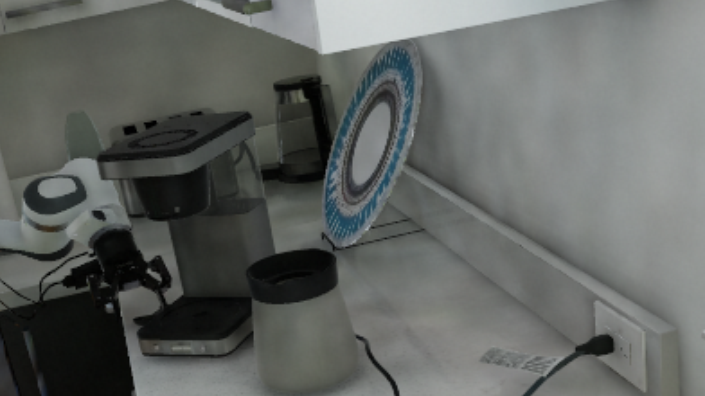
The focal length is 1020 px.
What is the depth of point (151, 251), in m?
2.277
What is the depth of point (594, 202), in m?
1.371
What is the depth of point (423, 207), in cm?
206.1
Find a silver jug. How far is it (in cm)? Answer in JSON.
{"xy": [299, 292], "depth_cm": 142.0}
